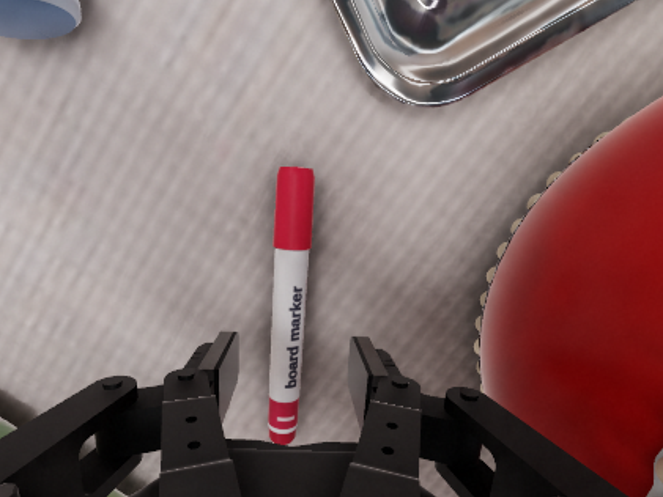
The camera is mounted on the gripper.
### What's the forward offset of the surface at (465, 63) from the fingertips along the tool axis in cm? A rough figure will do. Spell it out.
Four centimetres.

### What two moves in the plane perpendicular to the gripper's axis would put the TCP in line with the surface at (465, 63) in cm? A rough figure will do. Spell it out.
Right seven centimetres, up twelve centimetres.

